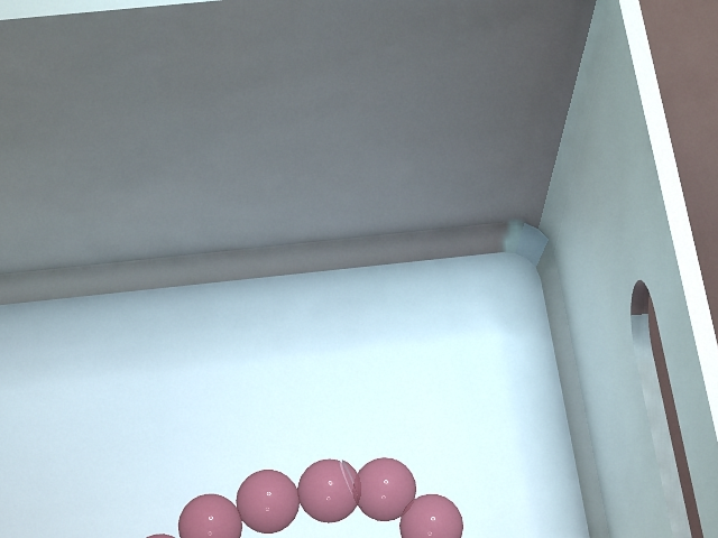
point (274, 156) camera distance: 35.5 cm.
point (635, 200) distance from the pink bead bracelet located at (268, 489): 9.3 cm.
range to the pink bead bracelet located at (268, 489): 35.8 cm.
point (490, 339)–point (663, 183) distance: 9.5 cm.
